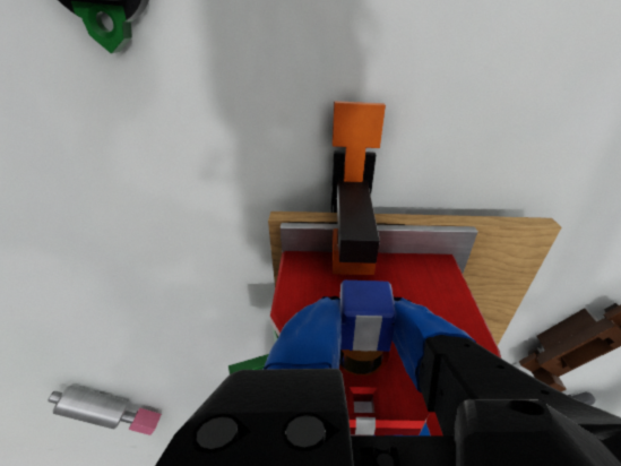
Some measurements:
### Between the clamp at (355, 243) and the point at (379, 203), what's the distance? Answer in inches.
3 inches

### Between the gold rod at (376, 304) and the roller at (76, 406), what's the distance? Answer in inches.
13 inches

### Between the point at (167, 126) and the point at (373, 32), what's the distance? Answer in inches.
4 inches

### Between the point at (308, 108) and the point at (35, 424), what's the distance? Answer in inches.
18 inches

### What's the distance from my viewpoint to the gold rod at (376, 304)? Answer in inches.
4 inches

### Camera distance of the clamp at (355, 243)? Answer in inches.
5 inches

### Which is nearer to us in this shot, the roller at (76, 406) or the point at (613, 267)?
the point at (613, 267)

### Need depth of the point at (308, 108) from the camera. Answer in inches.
7 inches

